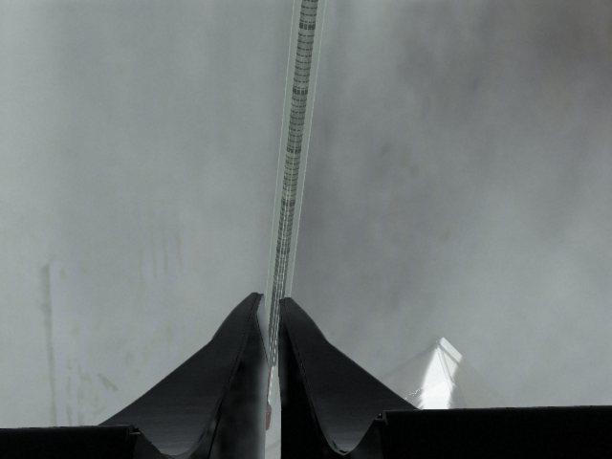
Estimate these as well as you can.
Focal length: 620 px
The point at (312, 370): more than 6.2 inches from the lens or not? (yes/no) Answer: No.
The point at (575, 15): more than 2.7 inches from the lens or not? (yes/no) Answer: Yes.
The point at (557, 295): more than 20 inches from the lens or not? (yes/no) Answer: No.
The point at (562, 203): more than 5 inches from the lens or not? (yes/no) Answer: Yes.
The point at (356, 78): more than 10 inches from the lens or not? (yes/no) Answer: No.
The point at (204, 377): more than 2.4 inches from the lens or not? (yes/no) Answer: Yes.
